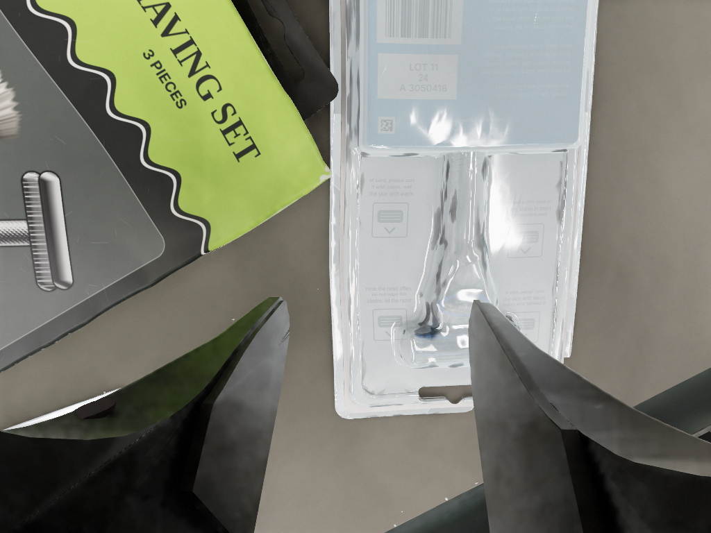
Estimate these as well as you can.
**Question:** The surface at x=655, y=181 closer than 60 millimetres to the fingertips?
A: Yes
B: No
**Answer:** B: No

**Question:** Which way is the surface at x=150, y=336, left or right of the gripper jaws?
A: left
B: right
**Answer:** A: left

**Question:** how far the surface at x=657, y=24 from gripper fingers
A: 177 millimetres
B: 25 millimetres
C: 92 millimetres
D: 48 millimetres
**Answer:** A: 177 millimetres

**Question:** Let me know the depth of the surface at x=150, y=336.
A: 228 millimetres
B: 98 millimetres
C: 150 millimetres
D: 348 millimetres
**Answer:** A: 228 millimetres

